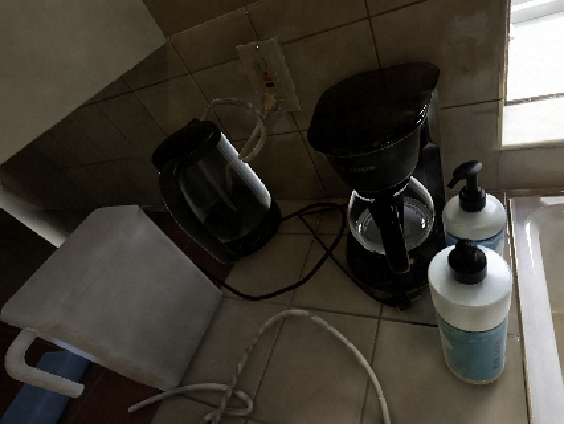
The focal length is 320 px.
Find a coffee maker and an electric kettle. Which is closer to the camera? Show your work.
Coffee maker: pixel (384, 232), depth ≈ 36.3 cm
Electric kettle: pixel (257, 233), depth ≈ 61.6 cm
Depths: 36.3 < 61.6
Answer: coffee maker
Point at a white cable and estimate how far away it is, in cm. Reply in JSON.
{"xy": [356, 351], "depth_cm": 37.7}
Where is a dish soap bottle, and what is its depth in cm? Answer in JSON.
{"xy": [483, 334], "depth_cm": 27.0}
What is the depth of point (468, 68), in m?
0.403
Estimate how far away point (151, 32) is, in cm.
48.6
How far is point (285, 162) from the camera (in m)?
0.626
